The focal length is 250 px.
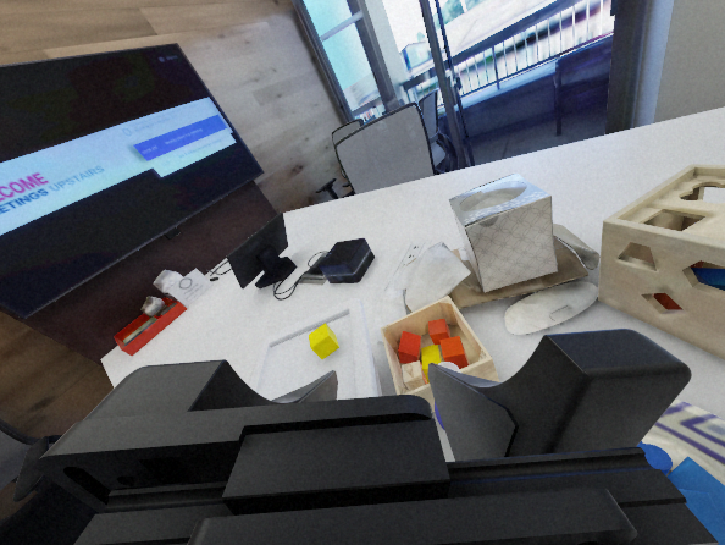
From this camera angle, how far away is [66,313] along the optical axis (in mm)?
1110

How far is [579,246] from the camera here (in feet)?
1.231

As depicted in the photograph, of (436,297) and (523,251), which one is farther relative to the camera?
(436,297)

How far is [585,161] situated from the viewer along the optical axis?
24.30 inches

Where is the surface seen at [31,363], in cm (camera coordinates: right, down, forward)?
(-152.8, 41.5, 122.9)

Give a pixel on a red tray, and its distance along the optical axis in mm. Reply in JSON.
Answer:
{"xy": [171, 315], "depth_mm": 1120}

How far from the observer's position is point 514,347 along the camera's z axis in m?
0.362

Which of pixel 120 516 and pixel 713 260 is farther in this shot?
pixel 713 260

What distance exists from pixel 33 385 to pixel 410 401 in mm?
2007

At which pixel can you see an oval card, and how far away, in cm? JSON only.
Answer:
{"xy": [535, 313], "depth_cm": 38.0}

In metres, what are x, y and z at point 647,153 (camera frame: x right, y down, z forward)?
(0.663, -0.277, 0.533)

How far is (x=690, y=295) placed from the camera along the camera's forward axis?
0.797 feet

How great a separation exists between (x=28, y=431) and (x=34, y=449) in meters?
0.420

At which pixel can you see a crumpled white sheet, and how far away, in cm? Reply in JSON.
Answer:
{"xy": [424, 274], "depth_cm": 46.5}

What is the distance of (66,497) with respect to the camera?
1.028 meters

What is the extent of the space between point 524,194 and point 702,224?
16.3cm

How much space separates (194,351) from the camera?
0.823 meters

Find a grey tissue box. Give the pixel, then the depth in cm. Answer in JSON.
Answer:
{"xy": [518, 225], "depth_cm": 32.2}

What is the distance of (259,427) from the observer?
39mm

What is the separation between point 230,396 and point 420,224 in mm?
770

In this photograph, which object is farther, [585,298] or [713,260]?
[585,298]
